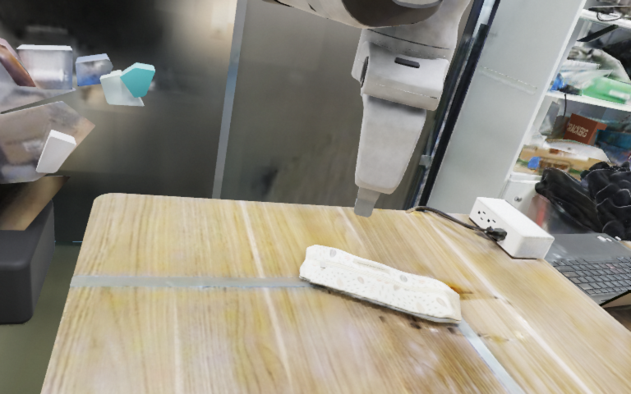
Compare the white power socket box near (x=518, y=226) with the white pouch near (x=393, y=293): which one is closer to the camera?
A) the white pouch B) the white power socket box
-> A
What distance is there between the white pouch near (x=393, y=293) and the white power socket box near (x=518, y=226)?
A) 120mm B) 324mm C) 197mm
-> B
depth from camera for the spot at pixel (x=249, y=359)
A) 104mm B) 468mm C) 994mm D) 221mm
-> B
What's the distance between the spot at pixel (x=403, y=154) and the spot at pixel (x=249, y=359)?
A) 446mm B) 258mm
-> B
